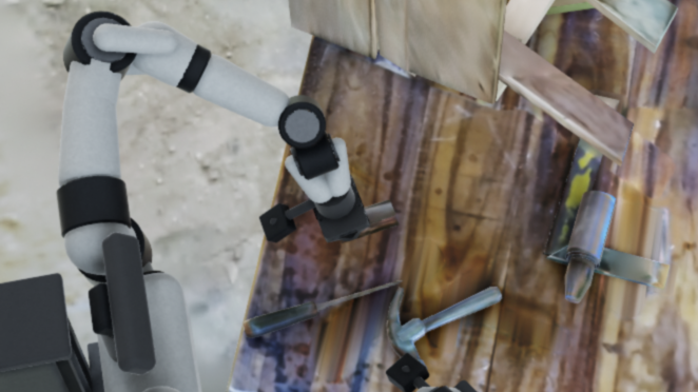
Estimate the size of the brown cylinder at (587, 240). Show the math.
Physical size ≈ 17.3 cm
Edge pixels: (571, 302), (600, 191)
Apparent size = sqrt((600 - 571)^2 + (302 - 191)^2) = 115 px
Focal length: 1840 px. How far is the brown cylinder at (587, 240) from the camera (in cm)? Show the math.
Depth = focal length * physical size / apparent size = 1840 * 17.3 / 115 = 276.8 cm
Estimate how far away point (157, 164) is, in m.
3.69
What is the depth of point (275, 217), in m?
2.58
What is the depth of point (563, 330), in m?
2.71
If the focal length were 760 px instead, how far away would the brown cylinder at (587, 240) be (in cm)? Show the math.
Depth = focal length * physical size / apparent size = 760 * 17.3 / 115 = 114.3 cm
